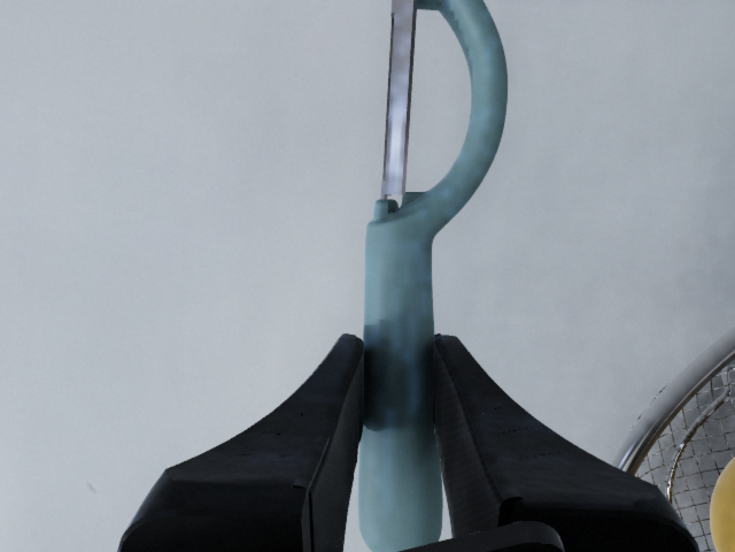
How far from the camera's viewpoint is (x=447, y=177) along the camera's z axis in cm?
11.6

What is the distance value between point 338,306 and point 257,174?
0.227 ft

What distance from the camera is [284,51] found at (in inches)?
7.84

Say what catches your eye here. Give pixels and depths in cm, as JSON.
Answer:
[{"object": "silver wire mesh basket", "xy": [672, 403], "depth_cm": 12.5}, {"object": "teal peeler", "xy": [392, 290], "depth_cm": 11.5}]

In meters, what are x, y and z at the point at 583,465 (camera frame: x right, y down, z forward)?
(0.030, 0.027, 0.064)

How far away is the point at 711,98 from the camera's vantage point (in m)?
0.180

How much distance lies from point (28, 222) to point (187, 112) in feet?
0.313

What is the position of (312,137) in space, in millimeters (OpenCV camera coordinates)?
(-24, -61, 200)

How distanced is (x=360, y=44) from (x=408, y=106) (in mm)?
103

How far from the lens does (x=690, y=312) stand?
187 mm

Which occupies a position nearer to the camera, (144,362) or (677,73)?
(677,73)

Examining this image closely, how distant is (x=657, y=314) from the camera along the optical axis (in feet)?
0.618

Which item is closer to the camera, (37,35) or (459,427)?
(459,427)

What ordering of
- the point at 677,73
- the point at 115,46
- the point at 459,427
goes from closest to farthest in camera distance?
the point at 459,427, the point at 677,73, the point at 115,46

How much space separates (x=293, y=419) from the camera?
81mm

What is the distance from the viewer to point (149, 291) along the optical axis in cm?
21.4

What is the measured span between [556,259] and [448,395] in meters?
0.115

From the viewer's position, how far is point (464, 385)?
0.092 meters
